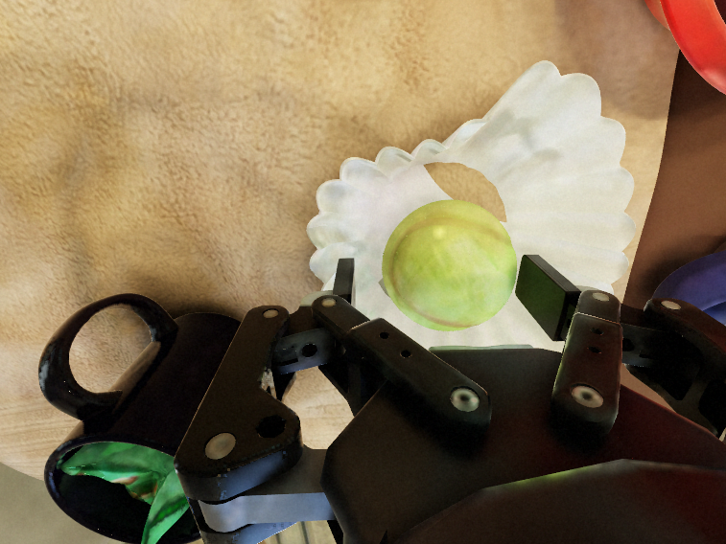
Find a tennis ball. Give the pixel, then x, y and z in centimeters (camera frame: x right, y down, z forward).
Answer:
[434, 254], at (3.0, -0.7, 14.5)

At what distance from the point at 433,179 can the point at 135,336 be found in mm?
219

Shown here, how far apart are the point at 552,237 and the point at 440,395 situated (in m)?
0.14

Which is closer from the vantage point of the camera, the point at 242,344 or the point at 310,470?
the point at 310,470

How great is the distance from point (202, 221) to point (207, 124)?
53 mm

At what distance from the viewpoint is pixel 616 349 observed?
8.6 cm

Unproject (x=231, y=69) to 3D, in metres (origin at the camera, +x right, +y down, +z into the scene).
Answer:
(-0.063, -0.097, 0.167)

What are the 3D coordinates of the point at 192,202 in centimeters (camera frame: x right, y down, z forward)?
(-9.5, -3.9, 19.5)

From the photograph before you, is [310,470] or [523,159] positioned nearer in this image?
[310,470]

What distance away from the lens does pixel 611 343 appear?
8.8cm

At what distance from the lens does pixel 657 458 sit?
0.219 feet

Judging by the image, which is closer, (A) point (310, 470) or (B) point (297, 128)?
(A) point (310, 470)

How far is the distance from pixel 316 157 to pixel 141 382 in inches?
5.61

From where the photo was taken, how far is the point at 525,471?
6.5 cm

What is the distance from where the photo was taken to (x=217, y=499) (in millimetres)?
66

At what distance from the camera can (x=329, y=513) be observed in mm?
72

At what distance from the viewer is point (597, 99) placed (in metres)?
0.13

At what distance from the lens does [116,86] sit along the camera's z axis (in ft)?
0.56
